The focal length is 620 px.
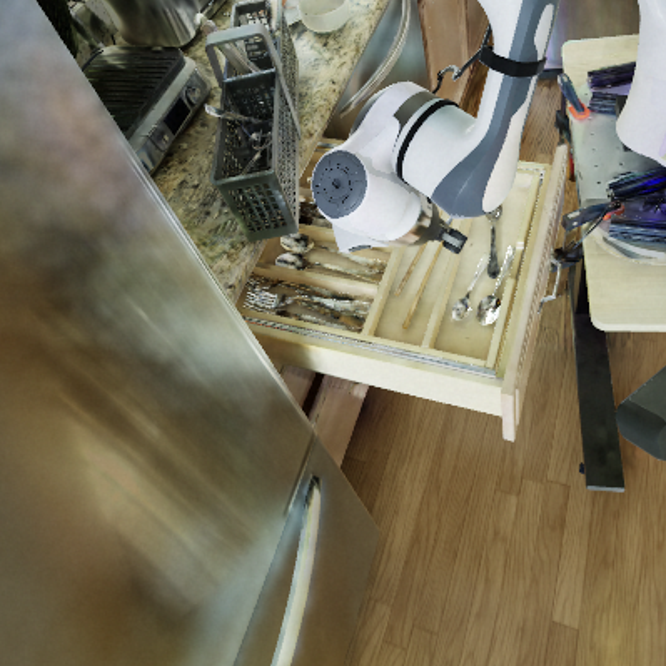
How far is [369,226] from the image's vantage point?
647 millimetres

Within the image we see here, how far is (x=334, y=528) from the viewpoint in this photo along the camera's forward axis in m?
1.24

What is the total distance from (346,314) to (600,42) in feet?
2.60

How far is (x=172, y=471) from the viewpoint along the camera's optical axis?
2.262 feet

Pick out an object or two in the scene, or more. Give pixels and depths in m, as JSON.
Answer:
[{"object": "open cutlery drawer", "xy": [458, 369], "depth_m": 0.888}, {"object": "gray cutlery basket", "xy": [286, 137], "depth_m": 0.974}]

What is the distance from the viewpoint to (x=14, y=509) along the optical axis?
1.659ft

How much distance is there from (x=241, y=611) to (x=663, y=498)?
1086mm

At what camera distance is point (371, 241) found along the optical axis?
0.75m

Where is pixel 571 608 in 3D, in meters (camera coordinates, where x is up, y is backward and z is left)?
(-0.584, -1.470, -0.532)

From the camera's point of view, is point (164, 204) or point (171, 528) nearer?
point (164, 204)

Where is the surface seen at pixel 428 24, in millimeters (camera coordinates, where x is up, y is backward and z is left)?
(902, -1664, -278)

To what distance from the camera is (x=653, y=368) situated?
166.7 centimetres

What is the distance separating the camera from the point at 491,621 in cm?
149.9

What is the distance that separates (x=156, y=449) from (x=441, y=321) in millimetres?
484

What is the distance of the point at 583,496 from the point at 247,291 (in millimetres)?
1007

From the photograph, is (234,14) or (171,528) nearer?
(171,528)

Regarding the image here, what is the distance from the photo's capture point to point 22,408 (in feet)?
1.60
